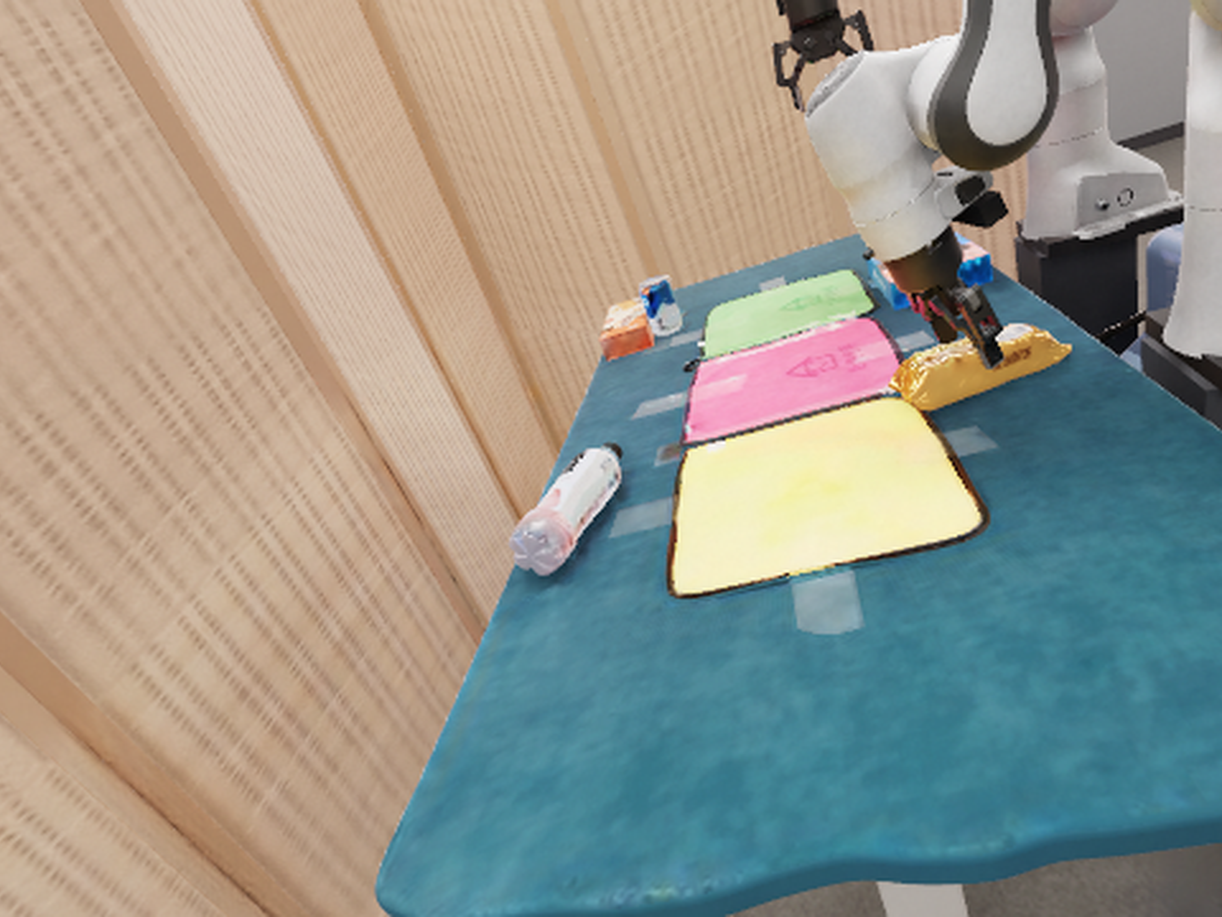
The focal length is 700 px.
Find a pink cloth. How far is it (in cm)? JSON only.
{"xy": [821, 355], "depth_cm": 102.5}
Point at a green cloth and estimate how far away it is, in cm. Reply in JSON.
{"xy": [800, 296], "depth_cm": 129.2}
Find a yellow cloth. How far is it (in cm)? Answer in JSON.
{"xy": [780, 513], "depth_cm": 70.8}
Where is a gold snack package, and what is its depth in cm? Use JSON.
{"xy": [930, 375], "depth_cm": 77.3}
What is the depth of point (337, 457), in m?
1.124
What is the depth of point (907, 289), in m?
0.739
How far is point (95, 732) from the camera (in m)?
0.850
